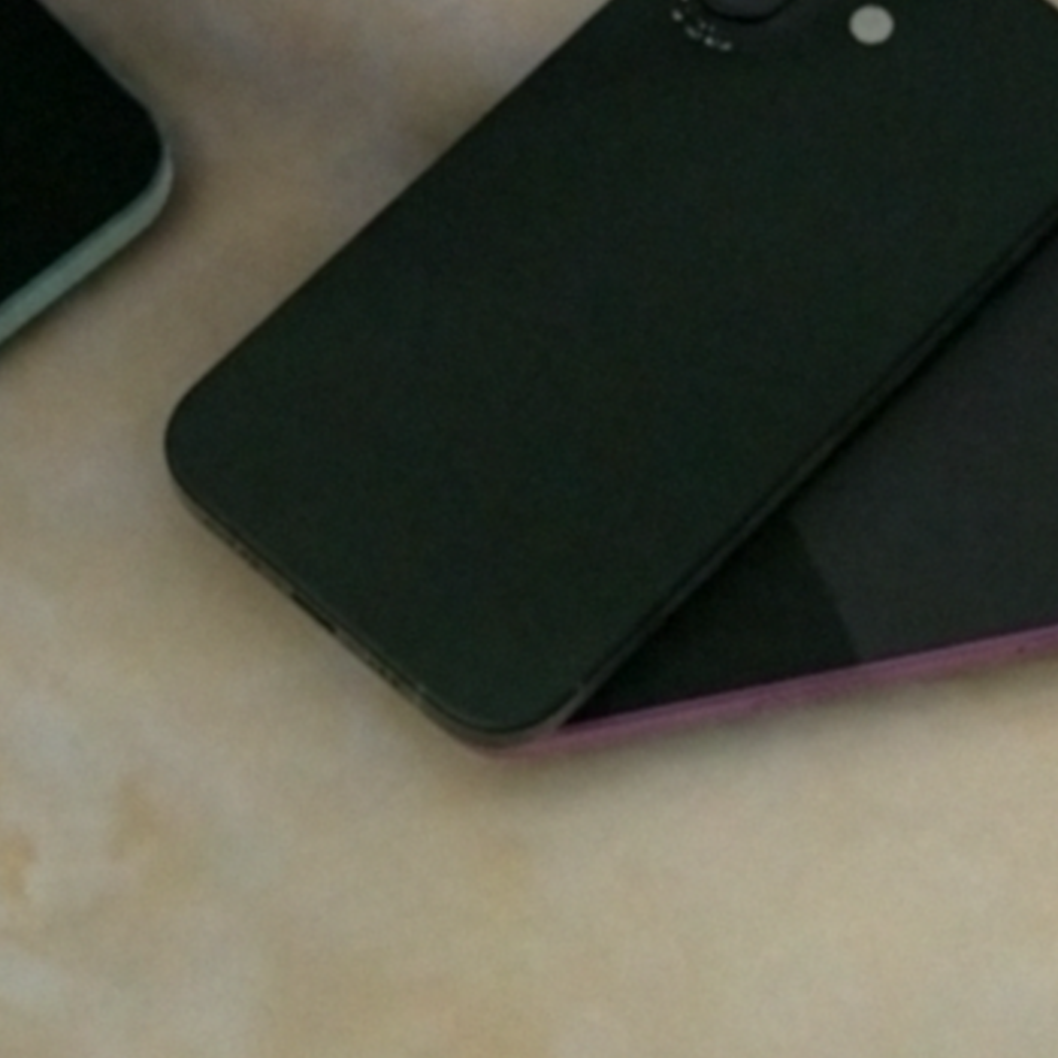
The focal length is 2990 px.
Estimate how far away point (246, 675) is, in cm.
42.8
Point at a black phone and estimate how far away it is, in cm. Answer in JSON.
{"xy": [953, 521], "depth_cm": 42.6}
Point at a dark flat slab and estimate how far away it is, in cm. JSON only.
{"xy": [856, 149], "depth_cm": 43.6}
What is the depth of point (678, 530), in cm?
41.5
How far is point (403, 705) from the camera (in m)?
0.428
